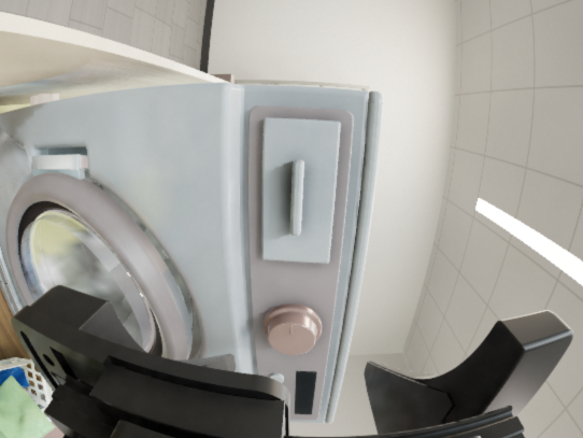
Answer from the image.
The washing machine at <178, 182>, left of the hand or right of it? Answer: Left, judging by the image.
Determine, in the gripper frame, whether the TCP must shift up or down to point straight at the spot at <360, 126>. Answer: Shift up.
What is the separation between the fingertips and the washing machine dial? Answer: Close to 67 mm.
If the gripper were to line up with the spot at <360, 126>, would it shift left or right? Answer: Right, I think.
